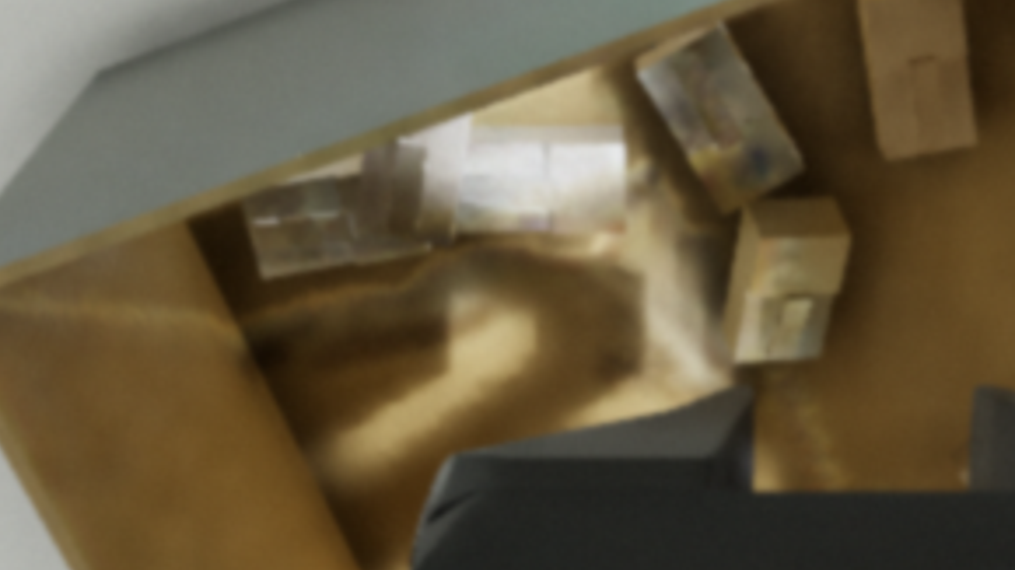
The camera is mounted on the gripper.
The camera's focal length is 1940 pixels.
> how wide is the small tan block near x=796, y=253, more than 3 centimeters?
no
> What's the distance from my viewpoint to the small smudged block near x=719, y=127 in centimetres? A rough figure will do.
24 centimeters
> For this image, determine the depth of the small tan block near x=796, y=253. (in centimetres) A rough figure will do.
24 centimeters
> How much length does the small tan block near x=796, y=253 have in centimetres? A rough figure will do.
2 centimeters
